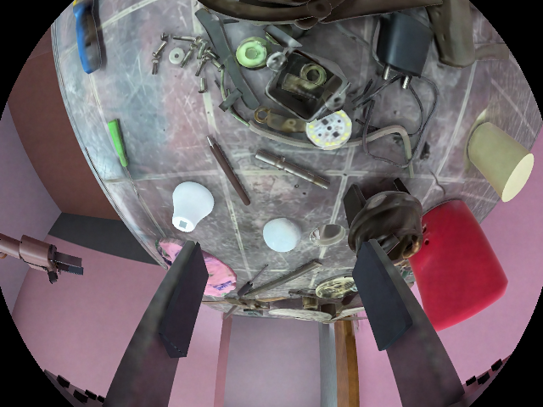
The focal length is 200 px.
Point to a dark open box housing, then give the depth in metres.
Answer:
(328, 86), 0.119 metres

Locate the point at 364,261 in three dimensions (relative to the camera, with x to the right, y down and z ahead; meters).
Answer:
(0.040, 0.025, 0.075)

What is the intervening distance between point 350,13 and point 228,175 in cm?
19.7

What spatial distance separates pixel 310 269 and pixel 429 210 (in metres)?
0.243

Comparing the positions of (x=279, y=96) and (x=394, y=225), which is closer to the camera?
(x=279, y=96)

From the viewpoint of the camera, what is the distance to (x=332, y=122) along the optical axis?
6.16 inches

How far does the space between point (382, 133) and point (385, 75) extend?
0.060 m

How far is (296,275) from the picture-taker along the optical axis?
37.3 cm

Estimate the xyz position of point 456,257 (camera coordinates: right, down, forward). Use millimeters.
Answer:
(257, 75, 177)

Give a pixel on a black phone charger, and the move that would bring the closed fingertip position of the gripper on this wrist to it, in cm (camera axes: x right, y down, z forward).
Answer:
(400, 41), offset (9.5, -15.1, 0.8)

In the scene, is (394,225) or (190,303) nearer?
(190,303)

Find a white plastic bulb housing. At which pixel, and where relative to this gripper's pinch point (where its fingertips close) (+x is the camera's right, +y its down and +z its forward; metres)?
(193, 198), offset (-0.099, -0.031, 0.140)

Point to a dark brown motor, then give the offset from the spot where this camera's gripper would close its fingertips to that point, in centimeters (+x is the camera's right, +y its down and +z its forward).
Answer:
(377, 218), offset (10.2, -1.1, 9.3)

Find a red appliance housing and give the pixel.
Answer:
[456,242]

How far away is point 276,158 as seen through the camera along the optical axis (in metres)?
0.199

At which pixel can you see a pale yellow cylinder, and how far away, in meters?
[486, 157], 0.129 meters

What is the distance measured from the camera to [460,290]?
5.96 inches

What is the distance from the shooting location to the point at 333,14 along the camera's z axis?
0.292ft

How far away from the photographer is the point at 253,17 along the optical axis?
7.8cm

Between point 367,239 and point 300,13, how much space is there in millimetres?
192

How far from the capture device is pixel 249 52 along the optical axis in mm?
120

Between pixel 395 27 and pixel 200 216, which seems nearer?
pixel 395 27

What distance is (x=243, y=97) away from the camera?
15.2 cm
